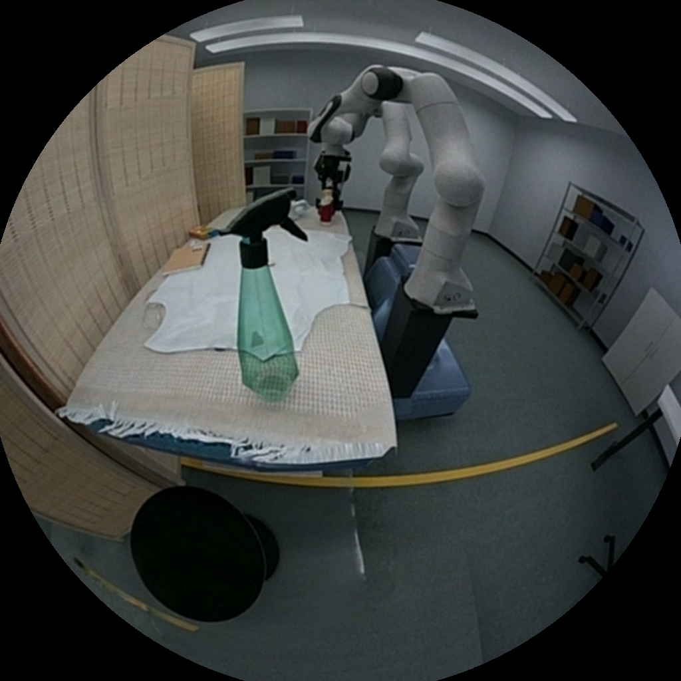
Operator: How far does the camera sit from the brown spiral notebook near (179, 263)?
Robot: 69.3 centimetres.
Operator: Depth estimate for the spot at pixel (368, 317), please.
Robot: 58.1 centimetres.
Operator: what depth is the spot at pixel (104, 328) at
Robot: 49.8 centimetres.
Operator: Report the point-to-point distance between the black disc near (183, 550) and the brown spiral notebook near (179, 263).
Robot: 87.2 centimetres.
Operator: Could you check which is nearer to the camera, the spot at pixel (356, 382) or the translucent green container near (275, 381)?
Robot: The translucent green container near (275, 381).
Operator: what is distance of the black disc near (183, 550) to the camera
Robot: 34.2 centimetres.
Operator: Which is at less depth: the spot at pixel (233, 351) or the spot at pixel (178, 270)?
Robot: The spot at pixel (233, 351).
